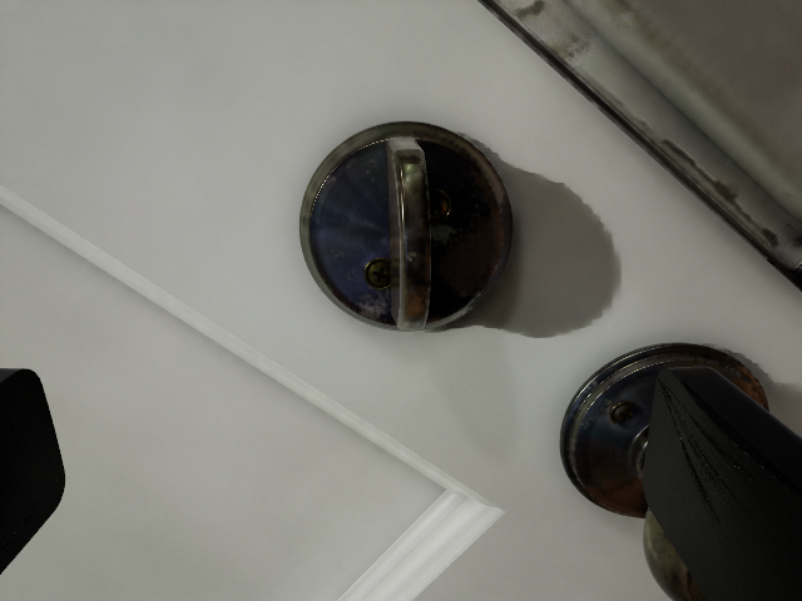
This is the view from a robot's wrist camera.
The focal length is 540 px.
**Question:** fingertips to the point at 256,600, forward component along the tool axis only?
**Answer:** About 103 mm.

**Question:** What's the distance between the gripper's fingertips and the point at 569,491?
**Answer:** About 137 mm.

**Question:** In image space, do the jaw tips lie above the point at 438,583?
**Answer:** Yes.

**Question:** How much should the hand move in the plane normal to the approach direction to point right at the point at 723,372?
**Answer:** Right 107 mm / down 31 mm.

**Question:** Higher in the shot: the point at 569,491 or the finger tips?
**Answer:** The finger tips.

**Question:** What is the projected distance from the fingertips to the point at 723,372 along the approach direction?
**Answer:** About 71 mm.

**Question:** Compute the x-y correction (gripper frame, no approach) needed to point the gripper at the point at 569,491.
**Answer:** Right 68 mm / down 85 mm.

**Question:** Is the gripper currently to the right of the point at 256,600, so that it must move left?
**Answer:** Yes.

